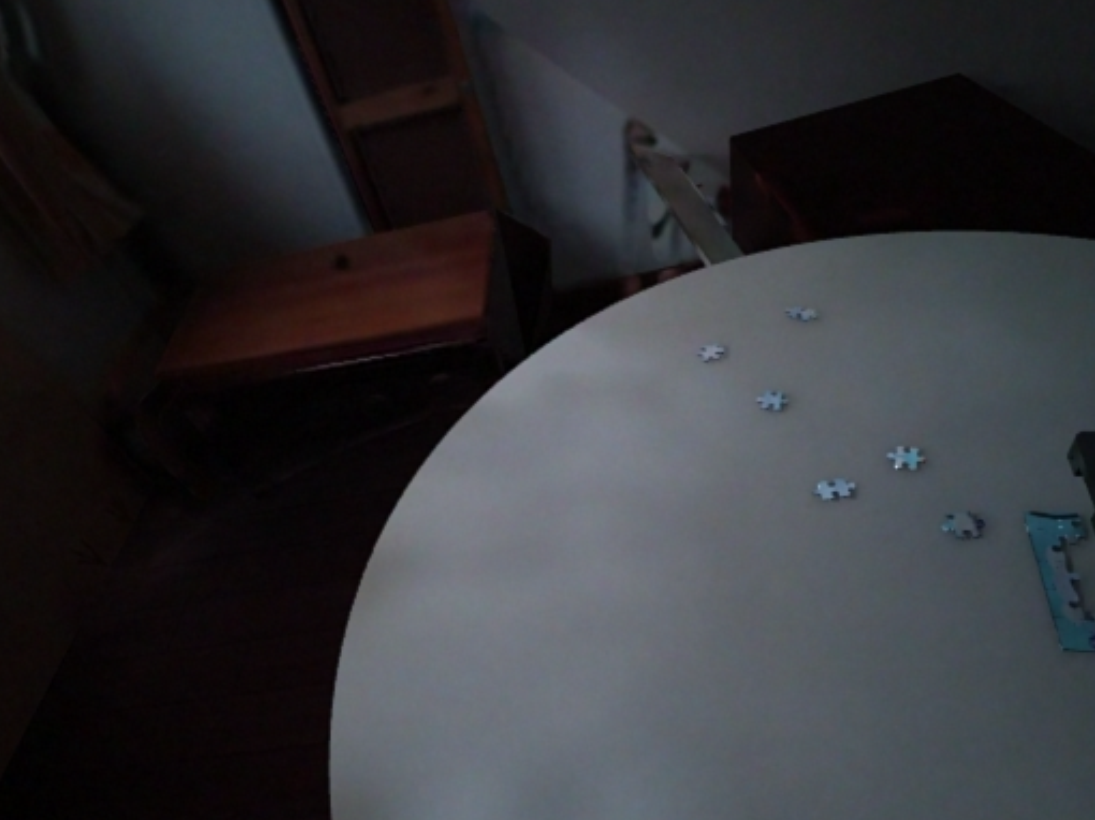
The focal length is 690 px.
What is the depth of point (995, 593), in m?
0.415
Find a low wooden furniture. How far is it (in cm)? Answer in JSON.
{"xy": [421, 301], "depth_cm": 137.3}
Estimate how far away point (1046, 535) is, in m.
0.429
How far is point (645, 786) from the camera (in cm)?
38.6
